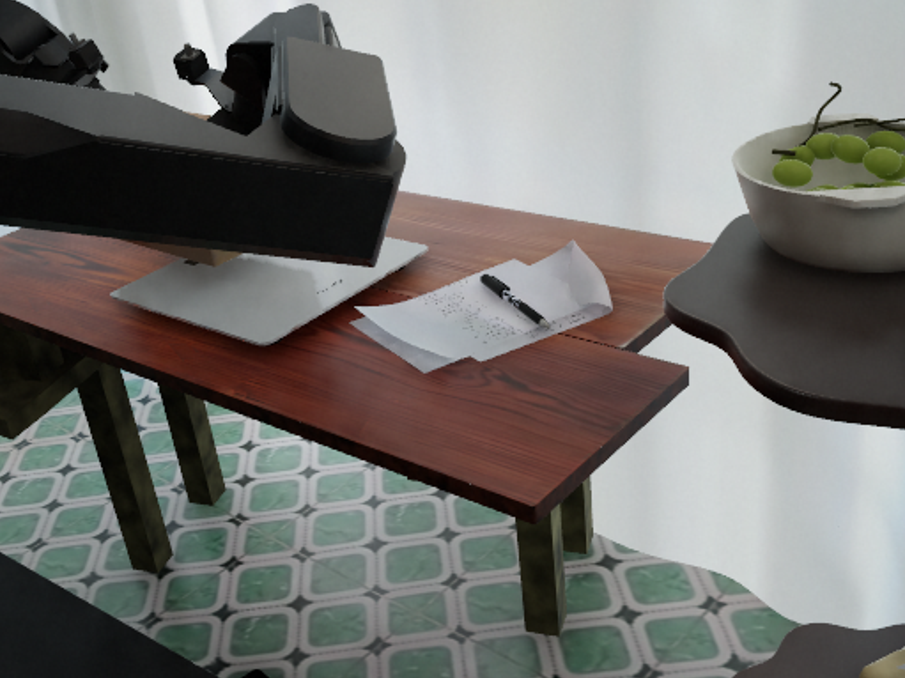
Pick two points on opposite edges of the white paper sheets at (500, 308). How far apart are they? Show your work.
Actual size ≈ 24.0 cm
Opposite edges: (381, 345), (603, 277)
Size in the image = √((603 − 381)² + (345 − 277)²) = 232 px
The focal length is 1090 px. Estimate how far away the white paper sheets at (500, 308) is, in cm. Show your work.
Depth = focal length × actual size / size in the image = 1090 × 24.0 / 232 = 112.8 cm
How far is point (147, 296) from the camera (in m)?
1.218
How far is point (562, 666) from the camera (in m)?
1.355
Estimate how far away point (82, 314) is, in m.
1.245
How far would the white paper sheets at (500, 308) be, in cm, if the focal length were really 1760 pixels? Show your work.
Depth = focal length × actual size / size in the image = 1760 × 24.0 / 232 = 182.1 cm
